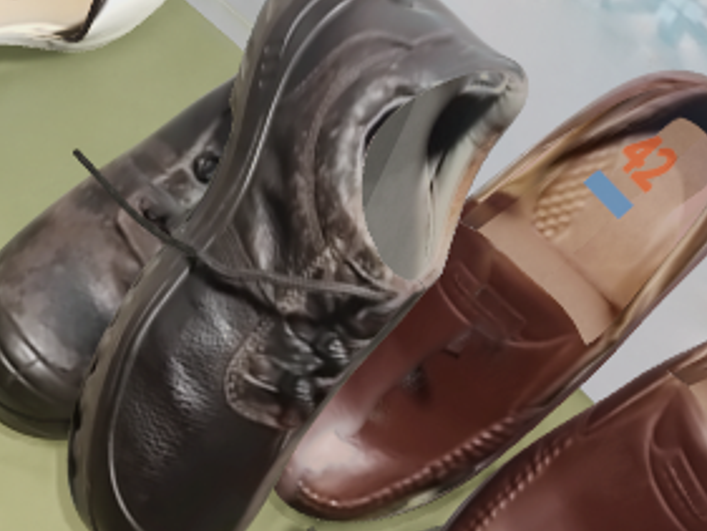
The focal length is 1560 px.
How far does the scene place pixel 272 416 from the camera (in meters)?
0.675

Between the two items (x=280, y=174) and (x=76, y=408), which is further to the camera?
(x=76, y=408)

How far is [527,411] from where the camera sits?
725 mm

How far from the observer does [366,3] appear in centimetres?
65.7

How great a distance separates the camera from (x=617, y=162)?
0.760 m

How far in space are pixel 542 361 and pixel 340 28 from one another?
0.177m

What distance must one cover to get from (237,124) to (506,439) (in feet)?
0.633

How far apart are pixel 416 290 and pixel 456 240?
3.48 inches

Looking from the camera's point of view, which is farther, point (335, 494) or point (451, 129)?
point (335, 494)

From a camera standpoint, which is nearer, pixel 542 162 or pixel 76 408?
pixel 76 408

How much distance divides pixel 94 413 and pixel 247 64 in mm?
170

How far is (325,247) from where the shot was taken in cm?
63.1

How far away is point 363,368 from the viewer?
2.425ft

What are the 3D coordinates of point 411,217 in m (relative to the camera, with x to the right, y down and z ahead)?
(0.025, -0.021, 0.700)

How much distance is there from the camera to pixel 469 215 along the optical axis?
75.5 cm

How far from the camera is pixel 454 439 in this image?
2.394 ft

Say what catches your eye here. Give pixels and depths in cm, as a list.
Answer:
- dark work boot [205,333]: 66.4 cm

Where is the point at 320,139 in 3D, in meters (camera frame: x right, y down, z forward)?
(-0.014, -0.051, 0.642)
